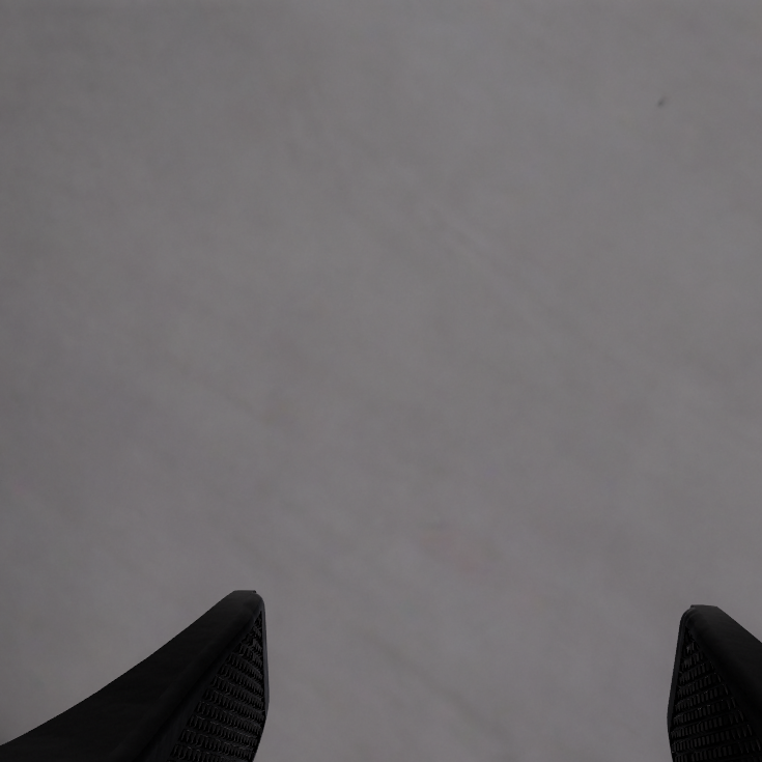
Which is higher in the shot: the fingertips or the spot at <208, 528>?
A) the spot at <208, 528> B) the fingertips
A) the spot at <208, 528>
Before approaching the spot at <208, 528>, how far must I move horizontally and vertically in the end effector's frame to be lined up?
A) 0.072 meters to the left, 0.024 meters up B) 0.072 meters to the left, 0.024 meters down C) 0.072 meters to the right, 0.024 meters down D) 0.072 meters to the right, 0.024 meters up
B) 0.072 meters to the left, 0.024 meters down
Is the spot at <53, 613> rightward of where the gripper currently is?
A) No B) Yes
A) No
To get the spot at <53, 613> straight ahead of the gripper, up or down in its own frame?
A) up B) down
B) down
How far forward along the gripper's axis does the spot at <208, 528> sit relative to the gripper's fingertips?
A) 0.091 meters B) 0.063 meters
A) 0.091 meters
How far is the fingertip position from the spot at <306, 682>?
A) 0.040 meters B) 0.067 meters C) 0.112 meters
C) 0.112 meters
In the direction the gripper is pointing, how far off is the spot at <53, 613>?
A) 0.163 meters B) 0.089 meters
B) 0.089 meters
